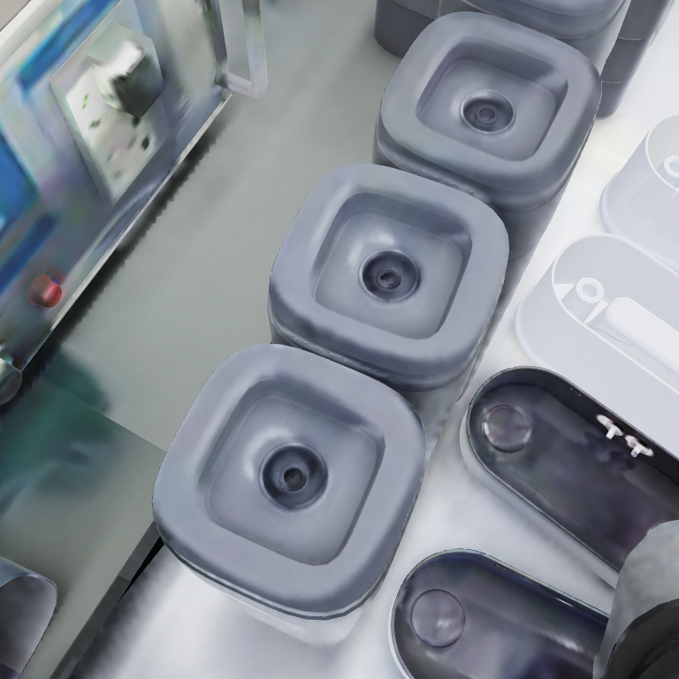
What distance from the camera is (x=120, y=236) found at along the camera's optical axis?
0.41 metres

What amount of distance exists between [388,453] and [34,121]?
0.646 ft

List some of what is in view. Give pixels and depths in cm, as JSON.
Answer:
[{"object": "grey rounded-square container", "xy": [292, 477], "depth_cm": 24.8}]

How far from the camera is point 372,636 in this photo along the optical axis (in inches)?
17.71

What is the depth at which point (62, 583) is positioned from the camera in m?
0.35

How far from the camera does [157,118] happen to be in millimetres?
377

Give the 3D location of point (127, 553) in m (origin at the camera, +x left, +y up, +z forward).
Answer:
(0.100, -0.102, 0.358)

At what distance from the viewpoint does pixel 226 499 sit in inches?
9.53

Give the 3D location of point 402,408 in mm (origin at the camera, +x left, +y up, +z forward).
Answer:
(-20, -22, 243)

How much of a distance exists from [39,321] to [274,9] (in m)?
0.27

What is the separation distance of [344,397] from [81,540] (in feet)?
0.61

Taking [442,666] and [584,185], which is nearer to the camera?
[442,666]

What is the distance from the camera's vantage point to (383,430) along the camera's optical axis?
0.788 ft

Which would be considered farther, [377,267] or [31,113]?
[31,113]

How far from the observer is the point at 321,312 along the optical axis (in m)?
0.26

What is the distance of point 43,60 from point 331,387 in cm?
17.4

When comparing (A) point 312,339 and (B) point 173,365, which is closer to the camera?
(A) point 312,339

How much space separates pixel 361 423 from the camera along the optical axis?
24.7 cm
